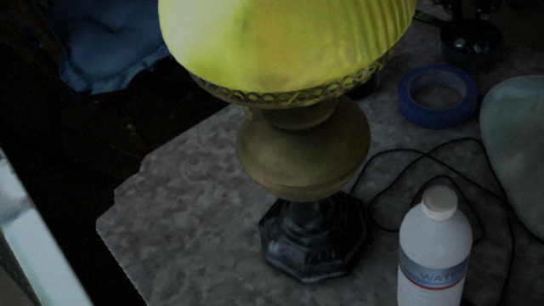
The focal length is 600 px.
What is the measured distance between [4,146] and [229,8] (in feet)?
5.00

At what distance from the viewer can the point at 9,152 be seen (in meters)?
1.71

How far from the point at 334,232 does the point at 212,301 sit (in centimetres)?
16.2

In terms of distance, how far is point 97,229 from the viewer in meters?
0.78

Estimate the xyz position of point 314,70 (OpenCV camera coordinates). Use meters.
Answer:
(0.029, -0.057, 0.411)

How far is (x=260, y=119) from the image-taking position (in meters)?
0.58

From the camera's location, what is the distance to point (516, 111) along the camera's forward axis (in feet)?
2.49

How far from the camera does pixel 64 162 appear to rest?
5.228ft

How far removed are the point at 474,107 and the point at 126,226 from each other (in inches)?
19.48

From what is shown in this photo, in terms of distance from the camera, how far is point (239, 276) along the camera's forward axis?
27.86 inches

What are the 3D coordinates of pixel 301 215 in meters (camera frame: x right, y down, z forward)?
(0.033, 0.070, 0.672)

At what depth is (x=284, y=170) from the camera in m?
0.56

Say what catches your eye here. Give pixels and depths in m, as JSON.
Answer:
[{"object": "blue tape roll", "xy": [462, 110], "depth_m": 0.798}, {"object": "wooden chair", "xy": [47, 80], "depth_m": 1.298}, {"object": "oil lamp", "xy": [294, 141], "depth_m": 0.555}, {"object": "black cord", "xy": [507, 203], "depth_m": 0.716}]

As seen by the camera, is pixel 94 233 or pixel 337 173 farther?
pixel 94 233

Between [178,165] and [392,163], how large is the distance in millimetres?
292

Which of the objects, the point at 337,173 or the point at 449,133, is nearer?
the point at 337,173

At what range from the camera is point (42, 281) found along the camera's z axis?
2.598ft
